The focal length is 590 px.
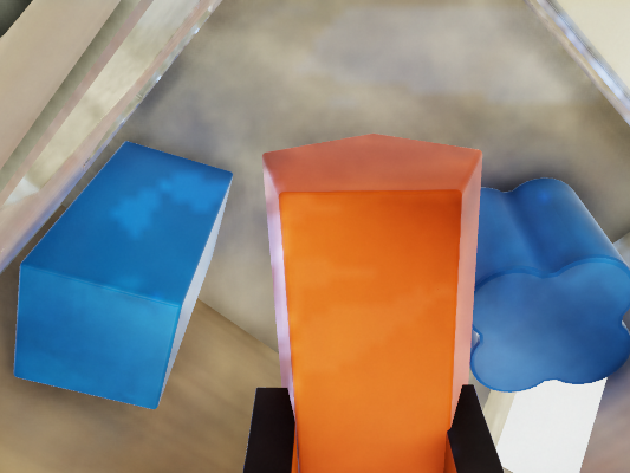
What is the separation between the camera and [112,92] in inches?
2.87

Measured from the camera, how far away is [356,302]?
0.093 m

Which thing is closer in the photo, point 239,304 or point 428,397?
point 428,397

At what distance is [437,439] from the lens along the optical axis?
0.333ft

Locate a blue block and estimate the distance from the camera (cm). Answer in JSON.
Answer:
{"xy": [148, 216], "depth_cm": 13.0}

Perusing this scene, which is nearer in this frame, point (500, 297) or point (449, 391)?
point (449, 391)

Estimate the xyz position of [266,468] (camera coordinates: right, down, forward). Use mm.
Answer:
(-8, 37, 94)

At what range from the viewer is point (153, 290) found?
111mm

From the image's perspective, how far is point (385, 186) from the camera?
0.287ft

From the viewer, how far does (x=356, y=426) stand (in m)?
0.102

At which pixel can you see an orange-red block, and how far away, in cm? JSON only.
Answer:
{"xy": [352, 253], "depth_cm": 8.9}

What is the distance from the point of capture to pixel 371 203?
8.6 centimetres

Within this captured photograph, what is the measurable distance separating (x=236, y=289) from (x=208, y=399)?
3.5 cm

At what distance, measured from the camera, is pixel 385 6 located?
137mm

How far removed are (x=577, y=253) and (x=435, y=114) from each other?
0.162 feet

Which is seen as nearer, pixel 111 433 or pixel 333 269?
pixel 333 269

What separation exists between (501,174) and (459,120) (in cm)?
2.0

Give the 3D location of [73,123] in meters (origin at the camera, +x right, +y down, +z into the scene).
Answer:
(-0.028, -0.013, 0.069)

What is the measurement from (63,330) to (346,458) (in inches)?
2.29
